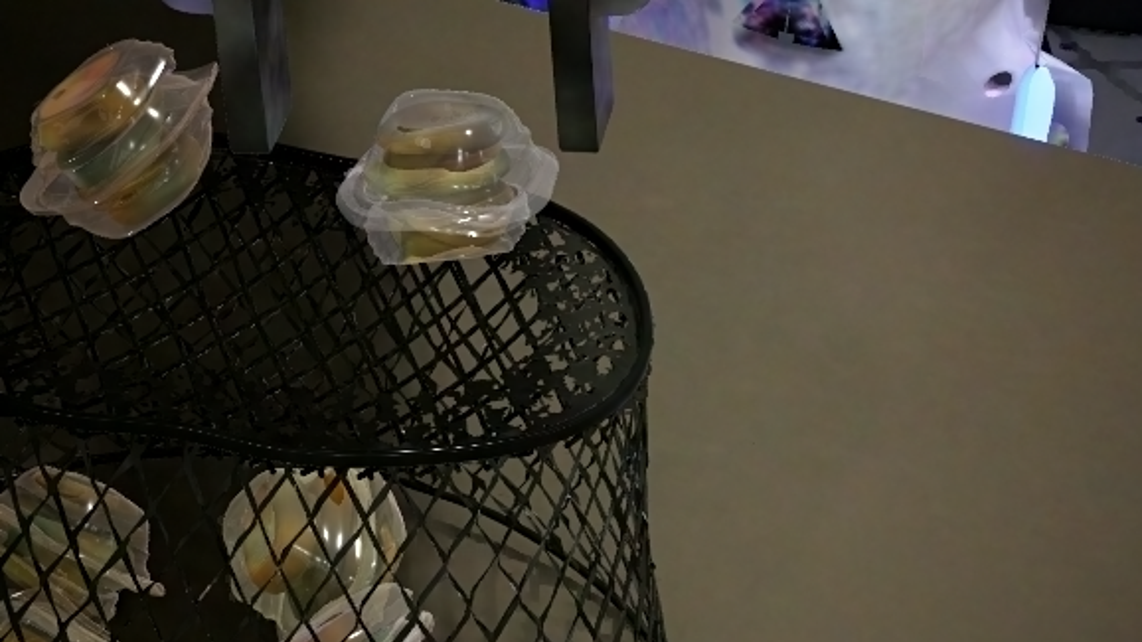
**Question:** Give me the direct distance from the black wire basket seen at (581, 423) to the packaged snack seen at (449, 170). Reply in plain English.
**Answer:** Approximately 5.7 cm.

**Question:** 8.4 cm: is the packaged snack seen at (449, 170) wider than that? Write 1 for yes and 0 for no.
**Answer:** 0

